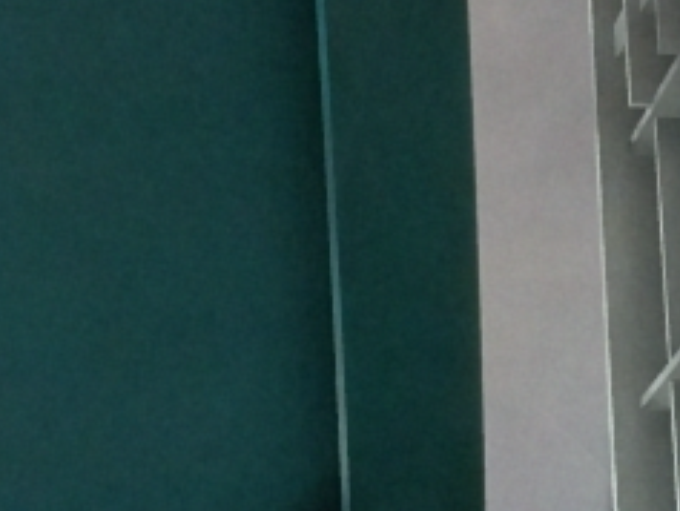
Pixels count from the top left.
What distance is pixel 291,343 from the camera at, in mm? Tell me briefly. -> From where the picture was taken, pixel 291,343 is about 96mm away.
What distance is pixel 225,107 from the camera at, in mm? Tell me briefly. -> From where the picture was taken, pixel 225,107 is about 93mm away.
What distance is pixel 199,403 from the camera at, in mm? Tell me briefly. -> From where the picture was taken, pixel 199,403 is about 97mm away.
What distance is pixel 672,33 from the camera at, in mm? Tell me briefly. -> From where the picture was taken, pixel 672,33 is about 295mm away.
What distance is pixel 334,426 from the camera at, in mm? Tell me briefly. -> From where the picture was taken, pixel 334,426 is about 97mm away.
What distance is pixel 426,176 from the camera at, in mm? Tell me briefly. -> From where the picture was taken, pixel 426,176 is about 89mm away.
